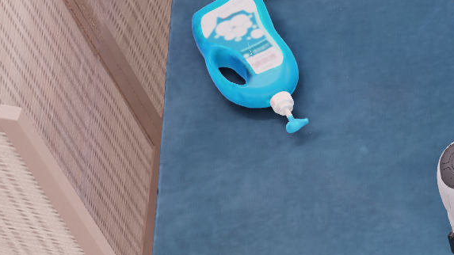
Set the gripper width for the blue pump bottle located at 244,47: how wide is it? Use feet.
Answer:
approx. 0.4 feet
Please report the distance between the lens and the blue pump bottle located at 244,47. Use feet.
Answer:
approx. 12.0 feet
